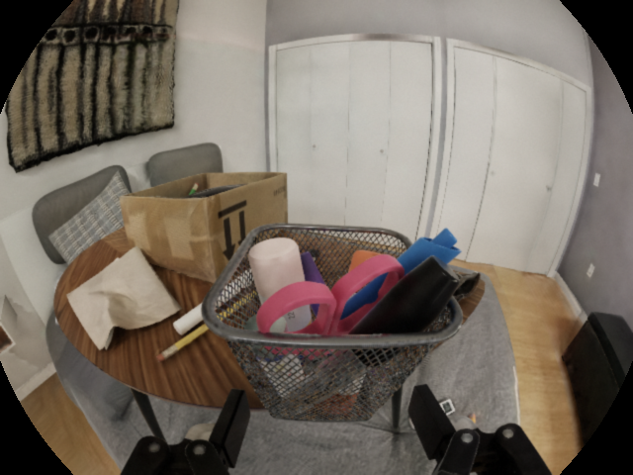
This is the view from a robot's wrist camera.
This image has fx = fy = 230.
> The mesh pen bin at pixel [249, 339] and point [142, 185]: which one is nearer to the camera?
The nearer one is the mesh pen bin at pixel [249, 339].
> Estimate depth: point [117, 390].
41.2 cm, roughly.
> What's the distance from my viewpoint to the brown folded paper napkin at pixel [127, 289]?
About 21.8 cm.
